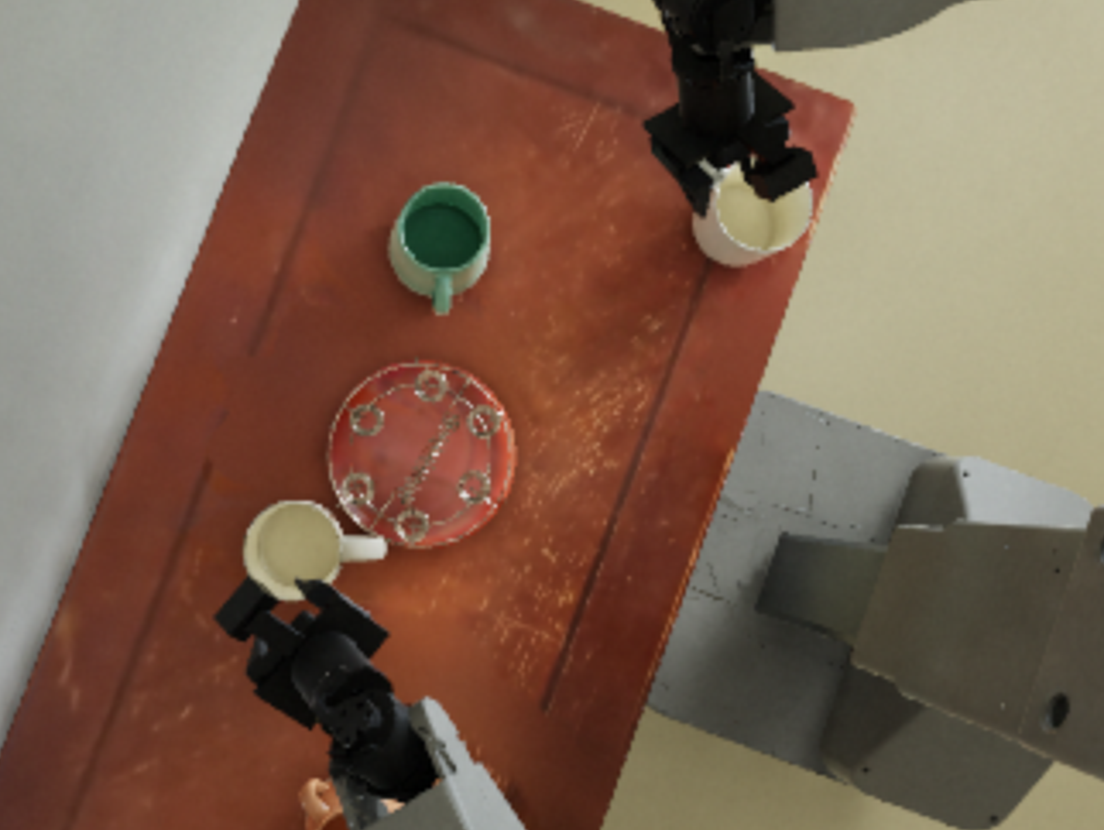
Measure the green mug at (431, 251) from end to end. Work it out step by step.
Physical size ~ 10.7 cm
Edges: (403, 280), (481, 202)
Size in the image = sqrt((481 - 403)**2 + (280 - 202)**2) = 110 px
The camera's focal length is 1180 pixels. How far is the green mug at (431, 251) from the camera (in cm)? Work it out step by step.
Distance from the camera = focal length * physical size / size in the image = 1180 * 10.7 / 110 = 114.8 cm
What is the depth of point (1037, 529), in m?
1.026
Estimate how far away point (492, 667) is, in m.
1.155
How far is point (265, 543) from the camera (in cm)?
115.4
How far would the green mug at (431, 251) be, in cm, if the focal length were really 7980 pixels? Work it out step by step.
Distance from the camera = focal length * physical size / size in the image = 7980 * 10.7 / 110 = 776.2 cm
